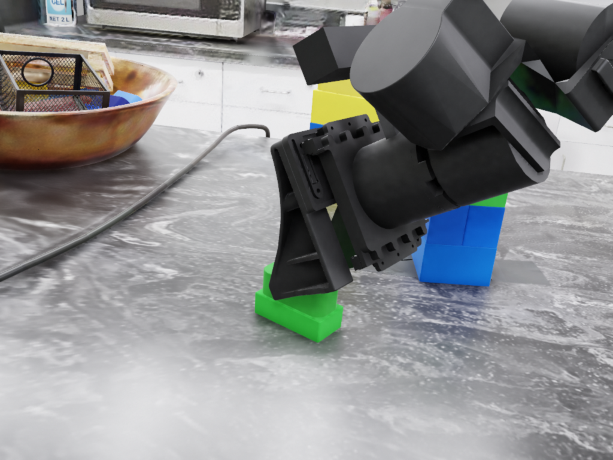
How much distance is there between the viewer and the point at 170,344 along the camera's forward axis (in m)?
0.473

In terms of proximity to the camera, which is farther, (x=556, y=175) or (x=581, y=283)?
(x=556, y=175)

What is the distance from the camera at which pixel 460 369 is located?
1.544 ft

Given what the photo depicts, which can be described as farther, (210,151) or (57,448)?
(210,151)

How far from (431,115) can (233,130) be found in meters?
0.637

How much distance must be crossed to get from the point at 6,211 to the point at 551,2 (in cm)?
54.1

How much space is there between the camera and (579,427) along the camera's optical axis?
421 mm

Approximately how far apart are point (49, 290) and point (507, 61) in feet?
1.279

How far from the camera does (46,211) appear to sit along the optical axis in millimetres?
669

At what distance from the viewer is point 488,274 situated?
0.585 m

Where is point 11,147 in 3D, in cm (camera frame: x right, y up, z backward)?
(-32.2, 9.0, -71.6)

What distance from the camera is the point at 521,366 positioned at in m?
0.480

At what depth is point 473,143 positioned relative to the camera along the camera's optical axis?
0.356 m

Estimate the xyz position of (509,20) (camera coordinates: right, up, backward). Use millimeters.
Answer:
(117, 121, -380)

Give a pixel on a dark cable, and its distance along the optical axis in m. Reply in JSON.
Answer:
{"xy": [82, 238], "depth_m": 0.605}

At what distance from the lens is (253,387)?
435mm

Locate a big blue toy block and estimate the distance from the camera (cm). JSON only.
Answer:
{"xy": [440, 269], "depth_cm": 58.4}

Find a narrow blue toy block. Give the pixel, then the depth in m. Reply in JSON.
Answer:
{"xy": [489, 227], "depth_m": 0.567}

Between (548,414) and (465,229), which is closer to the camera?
(548,414)

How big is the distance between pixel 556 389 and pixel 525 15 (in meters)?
0.252
